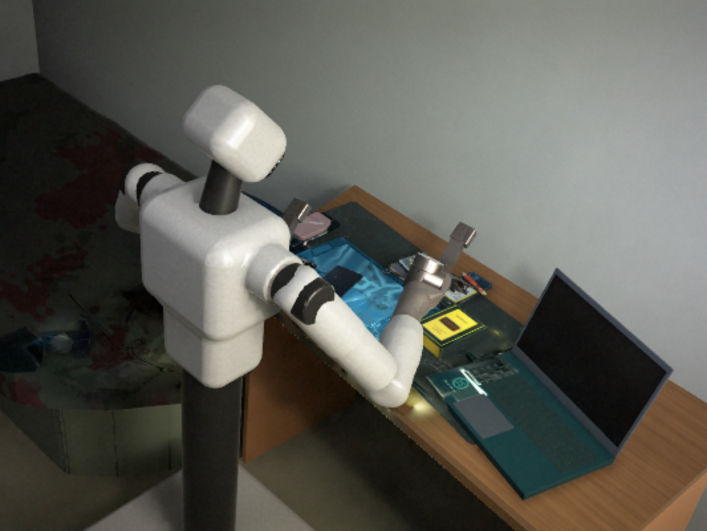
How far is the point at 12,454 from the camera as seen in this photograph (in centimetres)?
271.7

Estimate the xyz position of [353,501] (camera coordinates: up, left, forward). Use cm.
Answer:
(-71.2, 0.0, 270.8)

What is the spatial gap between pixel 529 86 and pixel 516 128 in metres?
0.12

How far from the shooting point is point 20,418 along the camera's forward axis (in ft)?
9.06

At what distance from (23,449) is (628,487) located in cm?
182.6

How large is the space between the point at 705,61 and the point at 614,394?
2.362 ft

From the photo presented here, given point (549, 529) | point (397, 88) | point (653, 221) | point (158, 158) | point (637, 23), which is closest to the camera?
point (549, 529)

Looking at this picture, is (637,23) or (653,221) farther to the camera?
(653,221)

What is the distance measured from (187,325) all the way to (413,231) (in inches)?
36.56

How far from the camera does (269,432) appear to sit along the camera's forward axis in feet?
9.15

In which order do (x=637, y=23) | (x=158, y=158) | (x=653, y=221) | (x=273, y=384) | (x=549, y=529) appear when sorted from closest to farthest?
(x=549, y=529) < (x=637, y=23) < (x=653, y=221) < (x=273, y=384) < (x=158, y=158)

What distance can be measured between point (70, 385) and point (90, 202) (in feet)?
3.02

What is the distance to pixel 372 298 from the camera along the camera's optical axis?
2.23 meters

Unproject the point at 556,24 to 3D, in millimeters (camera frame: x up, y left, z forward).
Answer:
(560, -472, 2086)

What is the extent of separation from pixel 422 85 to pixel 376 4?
10.13 inches

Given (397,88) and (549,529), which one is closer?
(549,529)

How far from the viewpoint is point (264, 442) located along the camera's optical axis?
2.80 meters

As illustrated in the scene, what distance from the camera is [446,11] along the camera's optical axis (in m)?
2.29

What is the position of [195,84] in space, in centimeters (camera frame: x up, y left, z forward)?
(64.2, 56.0, 317.3)

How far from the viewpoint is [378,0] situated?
2.44 meters

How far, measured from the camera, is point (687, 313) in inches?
83.46

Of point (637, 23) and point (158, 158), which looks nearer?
point (637, 23)

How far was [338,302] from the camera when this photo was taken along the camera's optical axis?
5.279 ft
